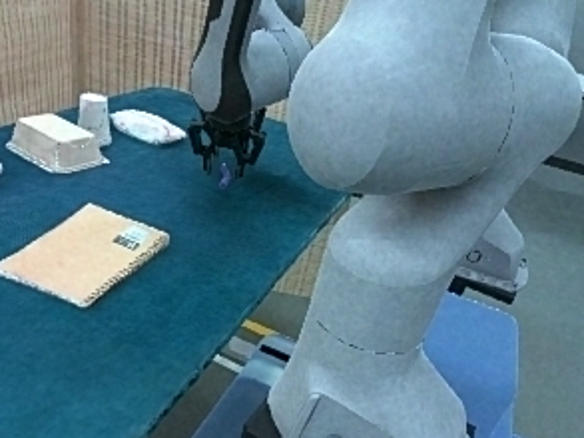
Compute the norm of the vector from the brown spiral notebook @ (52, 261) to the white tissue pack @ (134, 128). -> 54.9 centimeters
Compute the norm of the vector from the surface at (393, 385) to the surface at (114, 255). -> 44.9 centimeters
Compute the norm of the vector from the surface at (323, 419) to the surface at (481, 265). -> 51.9 centimeters
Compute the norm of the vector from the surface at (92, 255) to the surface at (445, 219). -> 50.1 centimeters
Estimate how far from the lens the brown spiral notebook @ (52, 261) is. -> 68.8 centimeters
